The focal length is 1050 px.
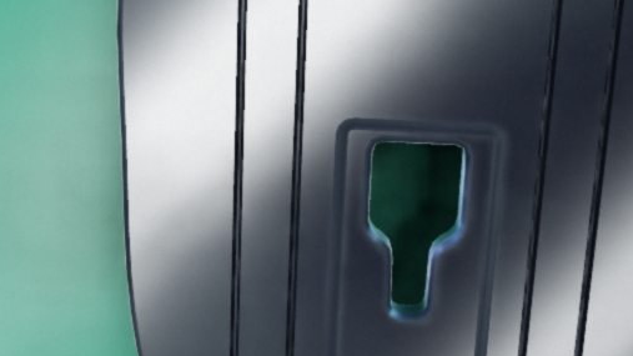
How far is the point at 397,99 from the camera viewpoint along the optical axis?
5.83 inches

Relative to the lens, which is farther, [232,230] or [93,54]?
[93,54]

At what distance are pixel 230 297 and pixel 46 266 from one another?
4.7 cm

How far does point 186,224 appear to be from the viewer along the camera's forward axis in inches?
6.04

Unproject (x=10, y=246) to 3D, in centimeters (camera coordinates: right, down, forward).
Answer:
(-5.4, 1.2, 18.7)

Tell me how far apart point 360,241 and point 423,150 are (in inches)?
1.26

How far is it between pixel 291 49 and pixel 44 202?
0.204ft

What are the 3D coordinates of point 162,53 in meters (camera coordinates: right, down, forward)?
(-0.021, -0.017, 0.148)

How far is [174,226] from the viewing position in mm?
154

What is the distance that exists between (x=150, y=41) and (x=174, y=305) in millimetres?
39

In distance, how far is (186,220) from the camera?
6.04 inches

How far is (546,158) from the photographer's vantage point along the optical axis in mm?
149

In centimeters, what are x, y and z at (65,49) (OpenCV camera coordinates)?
(-4.2, -2.1, 17.7)

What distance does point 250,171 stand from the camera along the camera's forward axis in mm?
151

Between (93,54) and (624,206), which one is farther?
(93,54)

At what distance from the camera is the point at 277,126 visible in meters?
0.15

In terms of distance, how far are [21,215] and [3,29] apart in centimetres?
3.2

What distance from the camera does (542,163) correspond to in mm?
150

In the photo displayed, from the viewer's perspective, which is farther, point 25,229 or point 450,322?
point 25,229

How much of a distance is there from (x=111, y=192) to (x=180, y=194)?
0.04 m

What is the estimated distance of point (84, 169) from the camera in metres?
0.18
